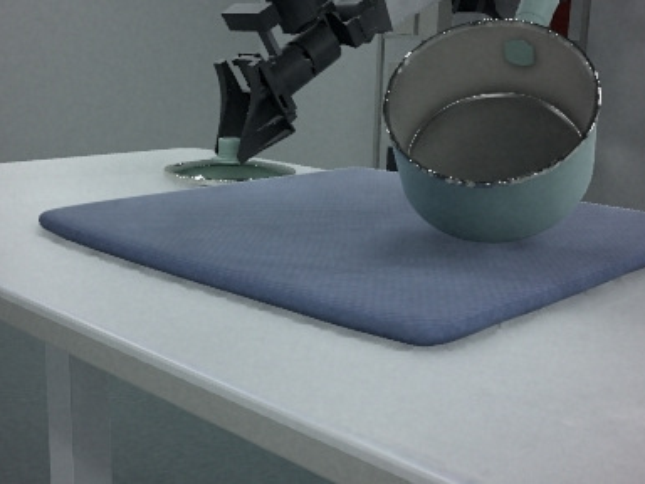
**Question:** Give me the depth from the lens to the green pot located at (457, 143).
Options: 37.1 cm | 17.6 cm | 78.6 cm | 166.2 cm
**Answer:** 78.6 cm

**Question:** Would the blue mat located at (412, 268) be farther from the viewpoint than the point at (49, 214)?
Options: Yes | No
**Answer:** No

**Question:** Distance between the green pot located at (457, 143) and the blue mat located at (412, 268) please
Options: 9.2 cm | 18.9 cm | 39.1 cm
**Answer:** 18.9 cm

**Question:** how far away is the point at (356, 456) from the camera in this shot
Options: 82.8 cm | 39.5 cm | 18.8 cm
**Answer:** 39.5 cm

